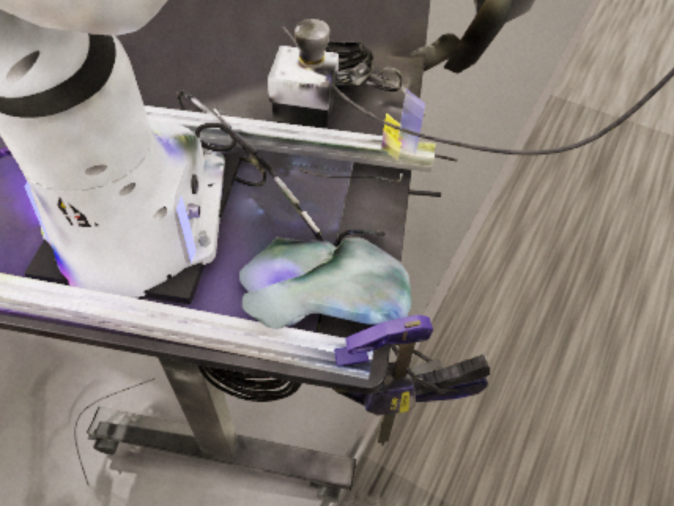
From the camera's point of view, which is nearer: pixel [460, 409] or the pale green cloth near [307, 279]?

The pale green cloth near [307, 279]

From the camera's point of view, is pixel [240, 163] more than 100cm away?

No

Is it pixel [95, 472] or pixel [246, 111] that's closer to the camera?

Pixel [246, 111]

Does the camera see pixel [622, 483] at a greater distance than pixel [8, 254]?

Yes

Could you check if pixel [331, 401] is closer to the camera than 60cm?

No

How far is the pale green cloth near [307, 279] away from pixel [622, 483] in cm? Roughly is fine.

Approximately 119cm

